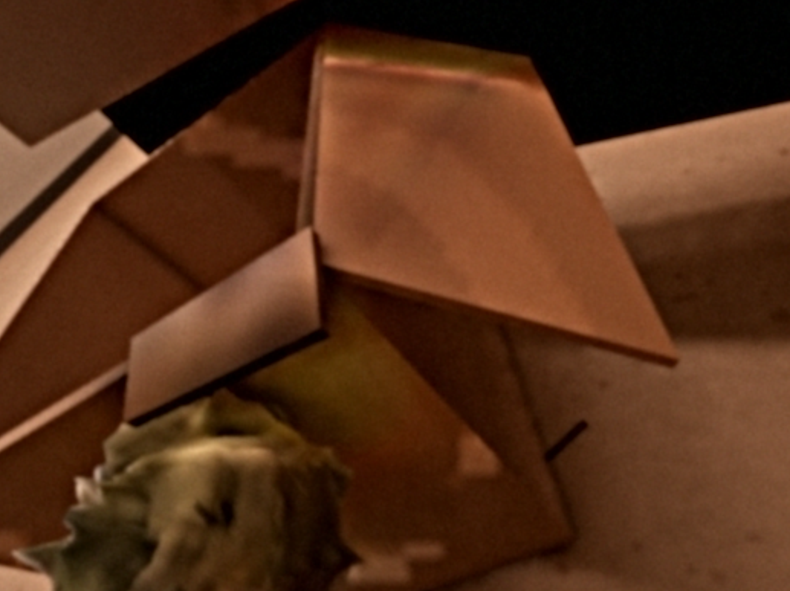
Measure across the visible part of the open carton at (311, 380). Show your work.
True size ≈ 43.3 cm
Edge pixels: (78, 217), (552, 549)
Size in the image = √((552 − 78)² + (549 − 217)²) = 579 px
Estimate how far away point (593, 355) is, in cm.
41.0
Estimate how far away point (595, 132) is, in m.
0.344
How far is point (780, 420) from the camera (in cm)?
31.2
